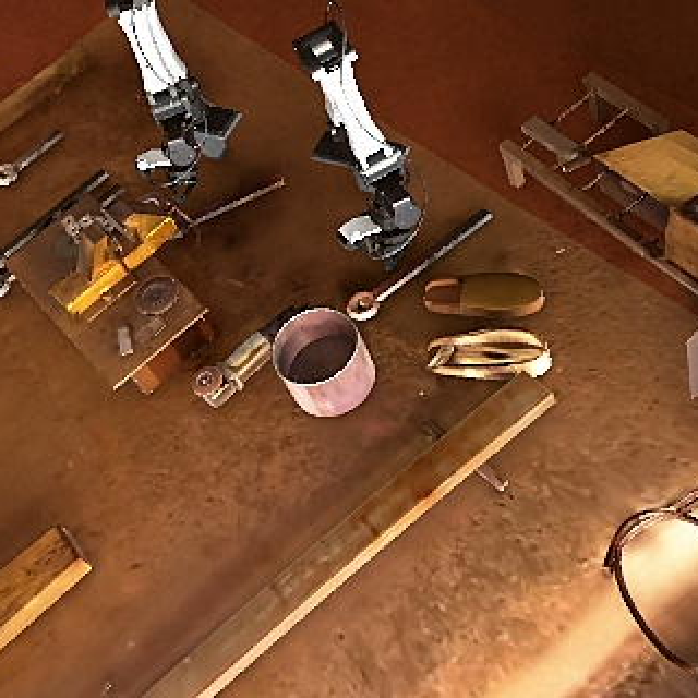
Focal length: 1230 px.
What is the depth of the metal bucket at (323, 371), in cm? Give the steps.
Physical size ≈ 22.2 cm
Edges: (299, 314), (347, 412)
Size in the image = √((347 - 299)² + (412 - 314)²) = 109 px
Distance from the camera = focal length · physical size / size in the image = 1230 · 22.2 / 109 = 250.5 cm
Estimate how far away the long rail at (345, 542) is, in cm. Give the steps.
Physical size ≈ 8.5 cm
Edges: (333, 529), (364, 564)
Size in the image = √((364 - 333)² + (564 - 529)²) = 47 px
Distance from the camera = focal length · physical size / size in the image = 1230 · 8.5 / 47 = 222.4 cm
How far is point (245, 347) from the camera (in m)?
2.578
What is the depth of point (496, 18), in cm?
295.6
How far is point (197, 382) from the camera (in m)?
2.561
